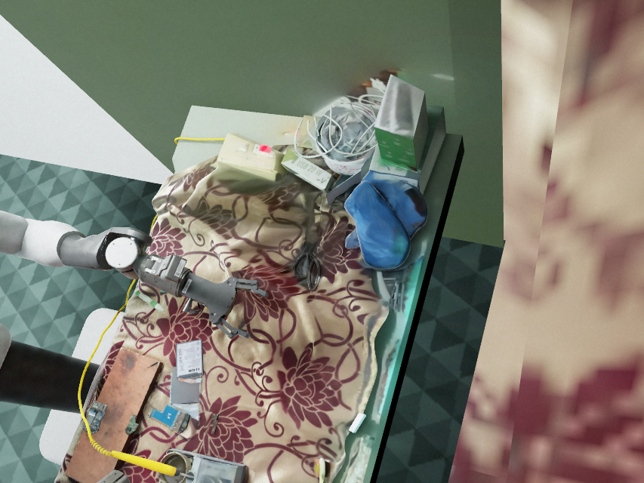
Depth estimate for the white tub at x=343, y=146, please. 122cm
Tell me the distance from the viewpoint to pixel x=203, y=121. 146cm
Less than 200cm between the lens and the green box at x=405, y=104? yes
depth of the blue pouch at x=377, y=213 113cm
Depth to pixel x=283, y=328, please. 118cm
is the wooden board at x=125, y=372 further away than 200cm from cam no
Please tell me the depth of pixel x=20, y=255 as seen from the camera. 119cm
